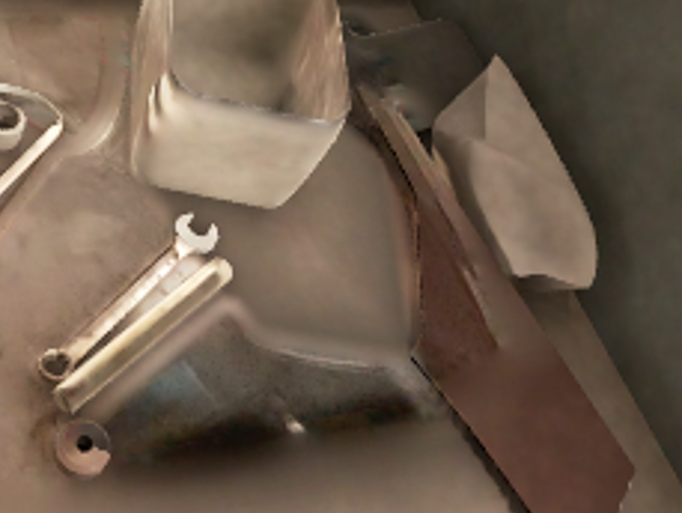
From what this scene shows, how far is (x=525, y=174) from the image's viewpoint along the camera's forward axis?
0.774m

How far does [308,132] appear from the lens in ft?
2.162

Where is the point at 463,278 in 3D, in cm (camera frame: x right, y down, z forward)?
(8.5, 1.4, 75.8)

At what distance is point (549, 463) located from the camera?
0.701 meters

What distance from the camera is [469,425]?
0.703 m

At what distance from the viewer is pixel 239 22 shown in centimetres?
79.5

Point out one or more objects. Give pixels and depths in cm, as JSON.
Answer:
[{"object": "square bin", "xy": [245, 31], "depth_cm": 80.3}, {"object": "brown board", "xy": [561, 481], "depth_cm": 69.6}, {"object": "round metal bar", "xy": [96, 374], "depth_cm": 59.5}]

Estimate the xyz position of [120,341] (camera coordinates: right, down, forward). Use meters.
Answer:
(-0.134, 0.051, 0.614)

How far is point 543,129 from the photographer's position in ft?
2.625

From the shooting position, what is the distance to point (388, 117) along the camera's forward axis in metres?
0.821

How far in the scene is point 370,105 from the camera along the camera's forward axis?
2.744 ft
